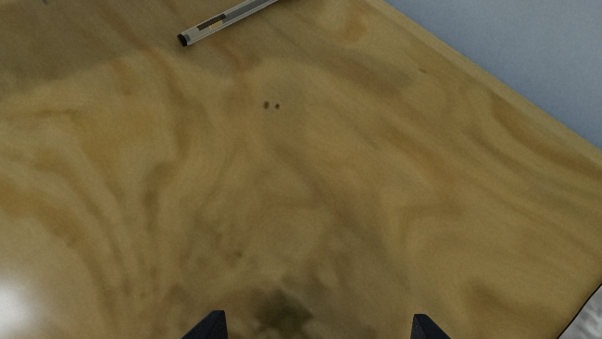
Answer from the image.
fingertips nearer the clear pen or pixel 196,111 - pixel 196,111
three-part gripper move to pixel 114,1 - 7 in left / 2 in up / 11 in forward
